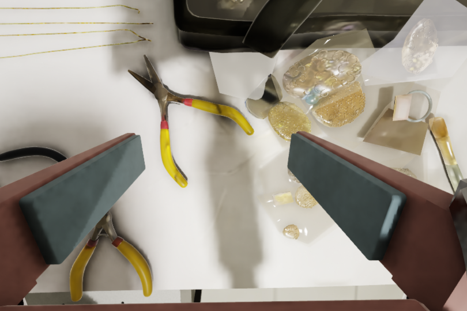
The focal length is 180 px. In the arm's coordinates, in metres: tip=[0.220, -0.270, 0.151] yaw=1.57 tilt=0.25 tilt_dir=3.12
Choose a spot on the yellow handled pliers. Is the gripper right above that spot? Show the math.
Yellow handled pliers: at (165, 97)
Where the gripper would land: (216, 141)
Gap right in the picture ≈ -0.046 m
Gap up in the picture ≈ 0.041 m
Picture right, in the arm's axes = (cos(yaw), sin(yaw)) = (cos(1.57), sin(1.57)) = (0.001, 1.000)
Picture up, in the arm's axes = (-sin(yaw), cos(yaw)) = (-1.000, 0.001)
Move = gap right × picture right + gap up × picture up = -0.046 × (0.001, 1.000) + 0.041 × (-1.000, 0.001) = (-0.041, -0.046) m
Goal = tip + move = (0.220, -0.270) + (-0.041, -0.046) = (0.179, -0.316) m
Distance to move = √((-0.041)² + (-0.046)²) = 0.062 m
Lined up (within 0.02 m)? 0.062 ≥ 0.02, so no
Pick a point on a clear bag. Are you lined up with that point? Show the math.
Clear bag: at (448, 33)
Where the gripper would land: (216, 141)
Gap right in the picture ≈ 0.177 m
Gap up in the picture ≈ 0.080 m
Picture right, in the arm's axes = (cos(yaw), sin(yaw)) = (cos(1.57), sin(1.57)) = (0.001, 1.000)
Picture up, in the arm's axes = (-sin(yaw), cos(yaw)) = (-1.000, 0.001)
Move = gap right × picture right + gap up × picture up = 0.177 × (0.001, 1.000) + 0.080 × (-1.000, 0.001) = (-0.080, 0.177) m
Goal = tip + move = (0.220, -0.270) + (-0.080, 0.177) = (0.140, -0.093) m
Distance to move = √((-0.080)² + 0.177²) = 0.194 m
Lined up (within 0.02 m)? 0.194 ≥ 0.02, so no
